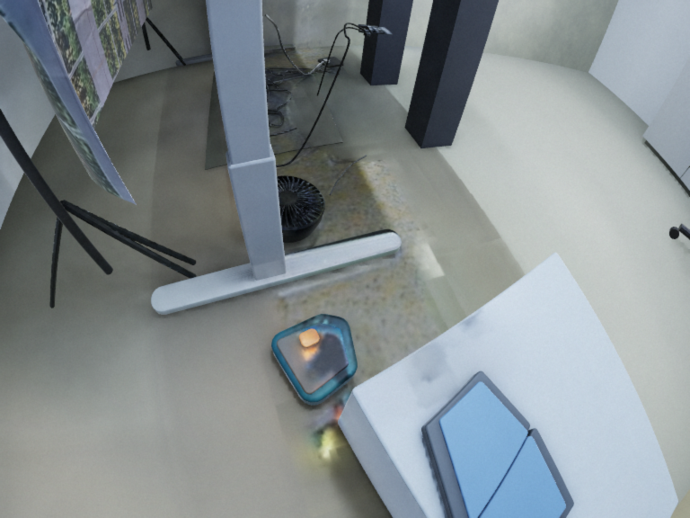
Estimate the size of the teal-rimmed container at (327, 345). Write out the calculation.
Physical span ≈ 16.1 cm
Opposite edges: (285, 374), (352, 341)
Span in the image = sqrt((352 - 285)^2 + (374 - 341)^2) = 75 px
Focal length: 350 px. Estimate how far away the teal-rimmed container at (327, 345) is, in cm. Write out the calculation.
Distance = focal length * physical span / span in the image = 350 * 16.1 / 75 = 75.1 cm
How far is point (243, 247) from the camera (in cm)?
90.7
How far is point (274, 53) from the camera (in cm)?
164.3
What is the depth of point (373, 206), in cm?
102.8
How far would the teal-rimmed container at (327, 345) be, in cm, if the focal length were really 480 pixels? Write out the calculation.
Distance = focal length * physical span / span in the image = 480 * 16.1 / 75 = 103.0 cm
